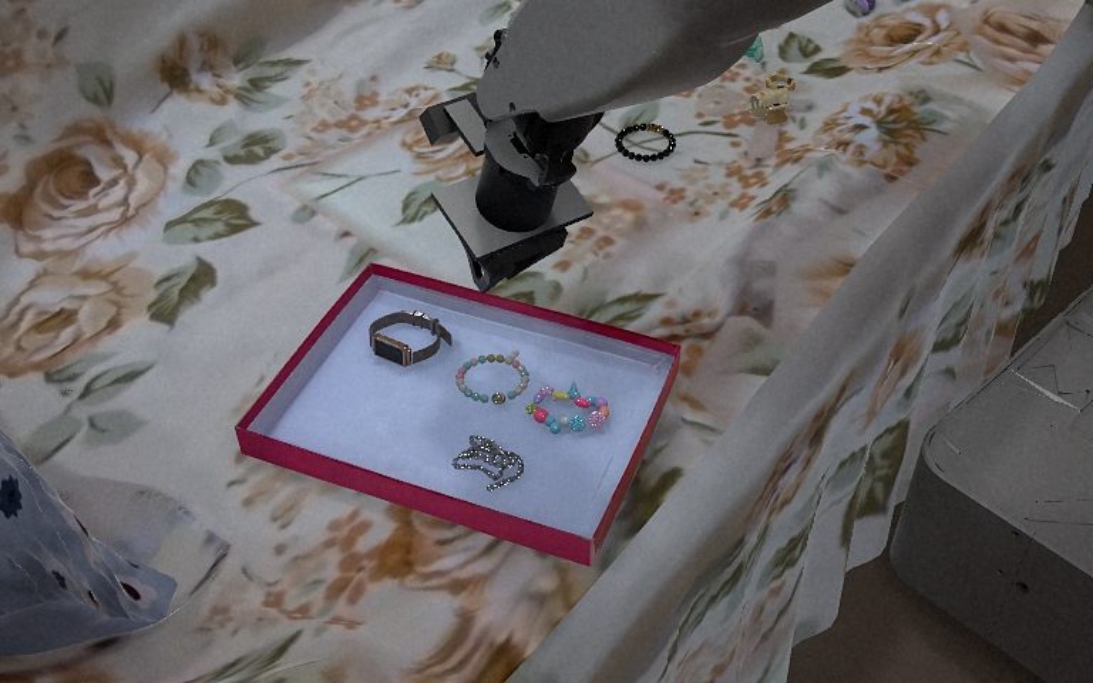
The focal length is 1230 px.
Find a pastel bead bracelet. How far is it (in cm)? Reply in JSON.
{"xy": [460, 383], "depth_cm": 100.8}
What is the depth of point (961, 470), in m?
1.276
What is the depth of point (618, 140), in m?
1.261
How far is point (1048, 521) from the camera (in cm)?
122.8
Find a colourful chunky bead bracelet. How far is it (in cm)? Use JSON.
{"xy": [595, 419], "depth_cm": 96.6}
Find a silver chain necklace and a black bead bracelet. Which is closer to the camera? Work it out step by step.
Silver chain necklace: at (491, 448), depth ≈ 95.7 cm
Black bead bracelet: at (658, 157), depth ≈ 124.2 cm
Depths: 95.7 < 124.2
Closer to the camera: silver chain necklace
